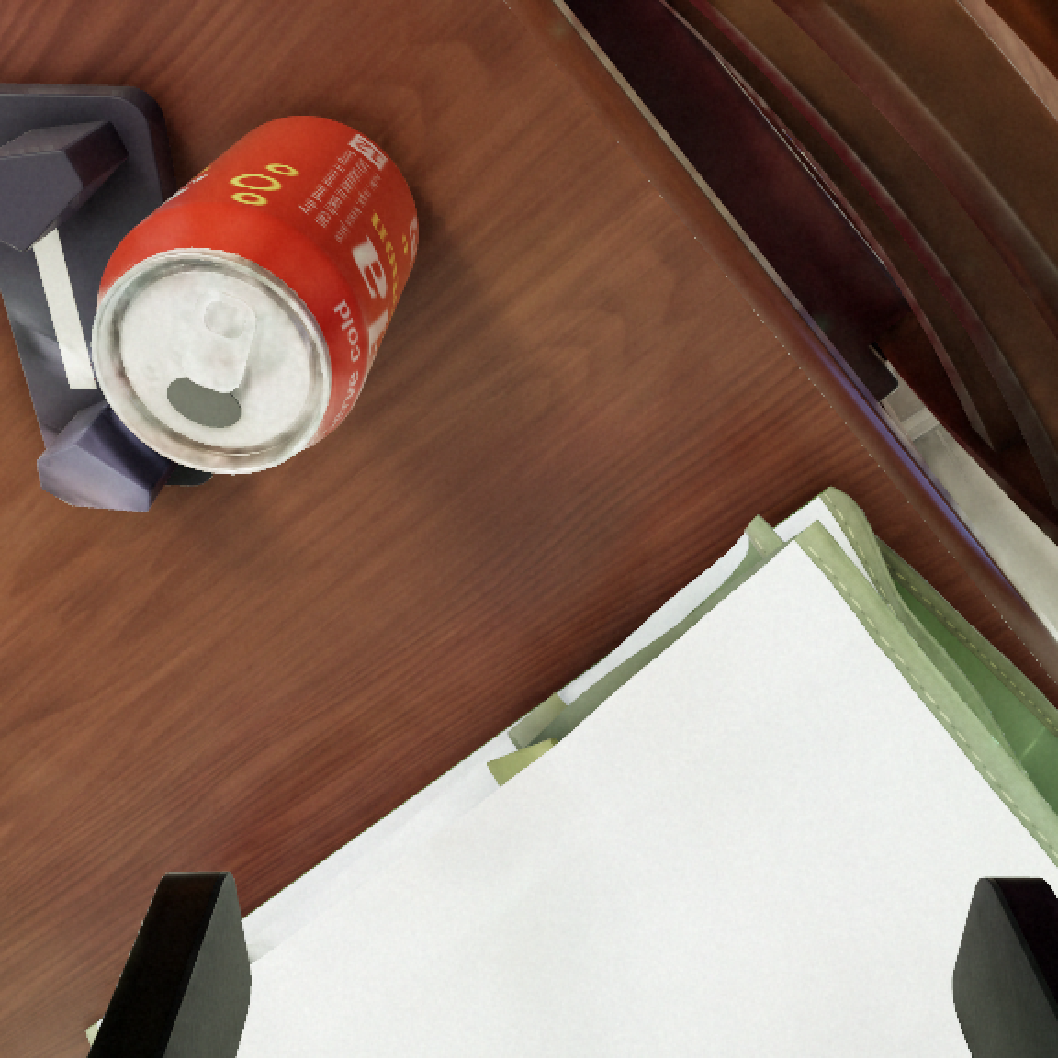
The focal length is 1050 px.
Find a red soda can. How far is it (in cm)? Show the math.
Position in the image: (327, 223)
Opposite edges: (166, 200), (360, 393)
Size in the image = sqrt((360 - 166)**2 + (393 - 200)**2) = 274 px
True size ~ 6.2 cm
Distance = focal length * true size / size in the image = 1050 * 6.2 / 274 = 23.8 cm
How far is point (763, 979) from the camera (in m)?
0.387
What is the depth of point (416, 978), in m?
0.414
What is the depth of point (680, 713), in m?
0.385
